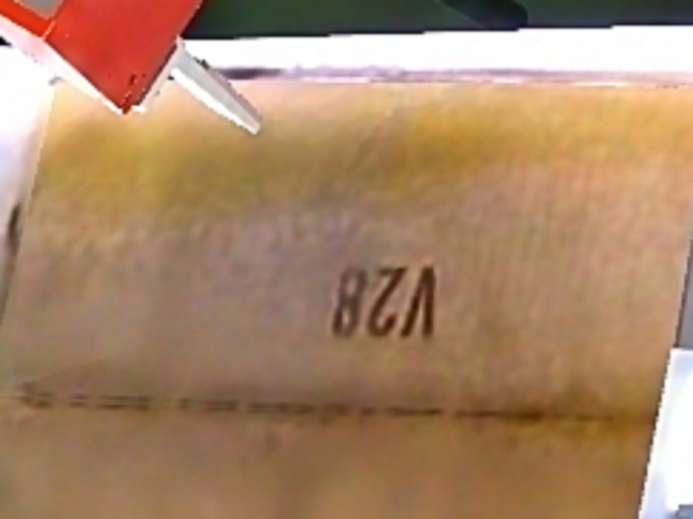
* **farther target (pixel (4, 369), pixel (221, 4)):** pixel (221, 4)
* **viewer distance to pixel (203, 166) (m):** 1.92
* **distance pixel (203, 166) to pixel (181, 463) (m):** 0.12
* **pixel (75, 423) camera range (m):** 1.92
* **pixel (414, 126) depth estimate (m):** 1.87
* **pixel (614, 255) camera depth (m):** 1.80
